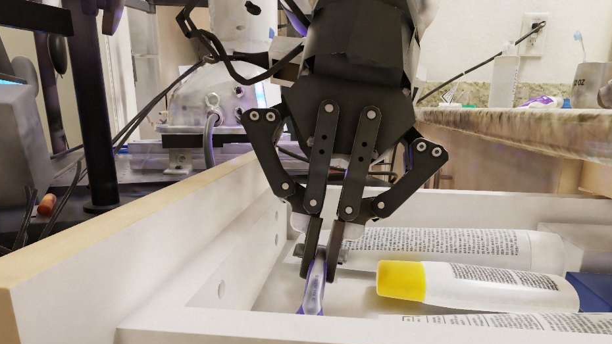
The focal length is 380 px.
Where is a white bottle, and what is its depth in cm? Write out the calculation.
Position in the image: (452, 283)
Endpoints: (425, 282), (579, 298)
Span in pixels = √((579 − 425)² + (298 − 282)²) = 155 px
True span ≈ 8.7 cm
Depth = focal length × true span ÷ span in pixels = 380 × 8.7 ÷ 155 = 21.3 cm
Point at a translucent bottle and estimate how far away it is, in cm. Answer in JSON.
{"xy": [503, 75], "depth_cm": 94.1}
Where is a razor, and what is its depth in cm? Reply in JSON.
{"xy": [314, 293], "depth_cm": 19.6}
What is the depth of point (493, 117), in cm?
44.1
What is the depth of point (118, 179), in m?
0.514
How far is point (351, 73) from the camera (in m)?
0.231
